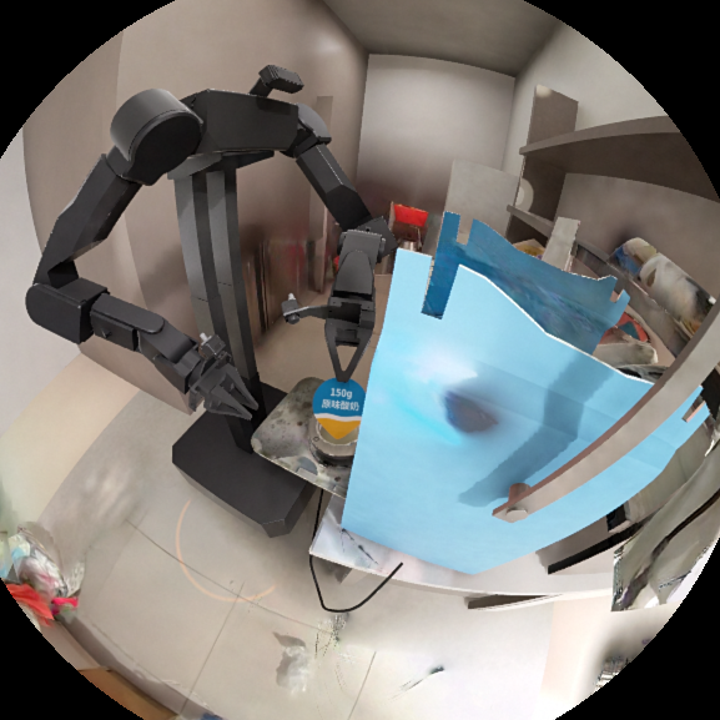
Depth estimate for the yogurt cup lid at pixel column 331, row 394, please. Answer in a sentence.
The yogurt cup lid at pixel column 331, row 394 lies at roughly 37.7 centimetres from the camera.

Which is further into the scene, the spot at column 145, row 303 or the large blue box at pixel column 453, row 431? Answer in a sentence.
When the spot at column 145, row 303 and the large blue box at pixel column 453, row 431 are compared by camera distance, the farther is the spot at column 145, row 303.

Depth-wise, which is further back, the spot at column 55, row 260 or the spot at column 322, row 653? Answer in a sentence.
Comparing the spot at column 55, row 260 with the spot at column 322, row 653, the object at greater depth is the spot at column 322, row 653.

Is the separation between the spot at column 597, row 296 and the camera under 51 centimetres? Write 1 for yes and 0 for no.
1

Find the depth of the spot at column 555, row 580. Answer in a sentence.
The depth of the spot at column 555, row 580 is 32.7 centimetres.

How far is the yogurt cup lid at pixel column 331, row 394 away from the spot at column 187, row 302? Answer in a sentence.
A straight line from the yogurt cup lid at pixel column 331, row 394 to the spot at column 187, row 302 would be 121.6 centimetres long.

